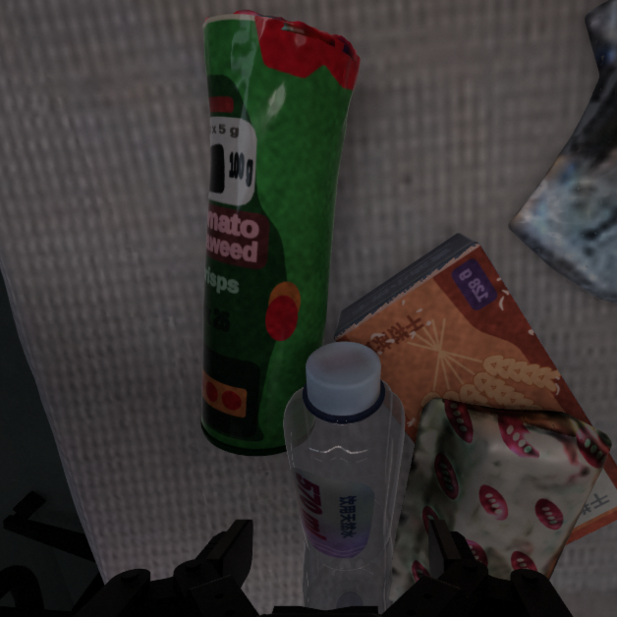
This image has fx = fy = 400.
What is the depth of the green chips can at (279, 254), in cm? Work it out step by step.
True span ≈ 20.4 cm
Opposite edges: (278, 453), (282, 17)
Apparent span = sqrt((282 - 278)^2 + (453 - 17)^2) = 436 px
Depth = focal length * true span / apparent span = 400 * 20.4 / 436 = 18.7 cm
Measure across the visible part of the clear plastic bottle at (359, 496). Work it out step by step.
True span ≈ 5.3 cm
Opposite edges: (295, 496), (395, 496)
Apparent span = 395 - 295 = 100 px
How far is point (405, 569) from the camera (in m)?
0.25
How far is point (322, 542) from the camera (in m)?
0.21
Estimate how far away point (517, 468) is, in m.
0.20
